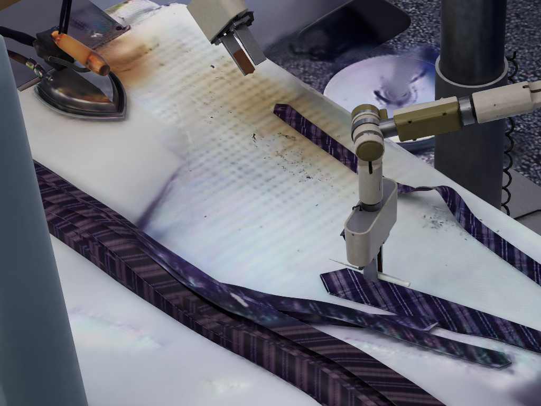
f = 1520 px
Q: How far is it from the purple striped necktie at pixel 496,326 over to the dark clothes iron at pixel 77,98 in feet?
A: 3.5 ft
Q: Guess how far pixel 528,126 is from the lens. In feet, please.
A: 15.0 ft
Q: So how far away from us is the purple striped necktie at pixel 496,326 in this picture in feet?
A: 9.0 ft
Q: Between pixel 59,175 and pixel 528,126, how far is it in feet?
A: 6.2 ft
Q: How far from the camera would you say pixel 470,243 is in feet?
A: 9.5 ft
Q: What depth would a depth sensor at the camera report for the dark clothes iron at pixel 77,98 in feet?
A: 10.7 ft
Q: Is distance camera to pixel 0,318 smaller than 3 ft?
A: no
